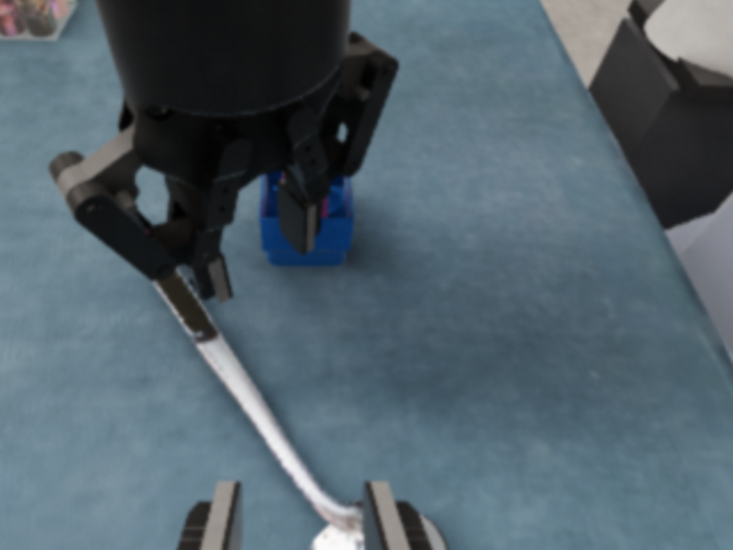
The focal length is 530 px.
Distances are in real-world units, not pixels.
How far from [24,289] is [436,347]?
291 mm

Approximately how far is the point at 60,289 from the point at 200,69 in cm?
30.1

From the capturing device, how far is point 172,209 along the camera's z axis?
20.4 cm

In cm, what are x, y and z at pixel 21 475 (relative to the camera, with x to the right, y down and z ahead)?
(-19.7, 11.1, 29.4)

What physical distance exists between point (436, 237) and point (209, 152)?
0.891ft

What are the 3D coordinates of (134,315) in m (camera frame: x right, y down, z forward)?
(-0.163, 0.026, 0.354)

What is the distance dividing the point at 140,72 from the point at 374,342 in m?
0.262

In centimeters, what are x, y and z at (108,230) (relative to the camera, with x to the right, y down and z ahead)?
(-8.5, -1.5, 16.3)

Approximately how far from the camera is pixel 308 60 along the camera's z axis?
0.134m

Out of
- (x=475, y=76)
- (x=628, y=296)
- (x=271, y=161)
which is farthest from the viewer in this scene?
(x=475, y=76)

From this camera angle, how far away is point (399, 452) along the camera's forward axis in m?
0.330

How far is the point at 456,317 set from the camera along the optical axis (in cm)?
38.3

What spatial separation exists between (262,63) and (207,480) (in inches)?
10.01

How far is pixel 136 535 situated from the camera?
0.289m

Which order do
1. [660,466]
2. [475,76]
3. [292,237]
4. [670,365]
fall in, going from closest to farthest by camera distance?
1. [292,237]
2. [660,466]
3. [670,365]
4. [475,76]

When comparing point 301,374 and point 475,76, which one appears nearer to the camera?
point 301,374

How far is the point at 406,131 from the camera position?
0.484m

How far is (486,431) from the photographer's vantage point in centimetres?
34.3

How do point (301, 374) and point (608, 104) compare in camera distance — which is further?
point (608, 104)

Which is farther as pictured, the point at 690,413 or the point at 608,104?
the point at 608,104

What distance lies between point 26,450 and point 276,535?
15.2 cm

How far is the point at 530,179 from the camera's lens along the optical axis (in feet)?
1.520

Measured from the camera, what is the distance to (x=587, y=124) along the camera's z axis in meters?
0.510
